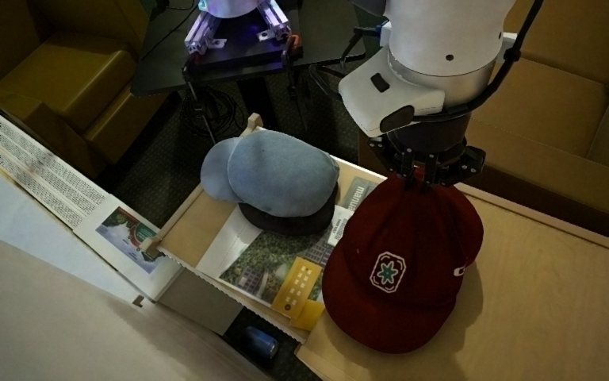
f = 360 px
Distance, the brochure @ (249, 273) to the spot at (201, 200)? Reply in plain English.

About 20.2 centimetres.

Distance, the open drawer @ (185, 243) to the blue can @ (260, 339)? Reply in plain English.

About 63.7 centimetres.

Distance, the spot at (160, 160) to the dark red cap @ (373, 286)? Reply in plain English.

About 153.6 centimetres.

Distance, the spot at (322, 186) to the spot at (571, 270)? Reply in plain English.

About 40.5 centimetres.

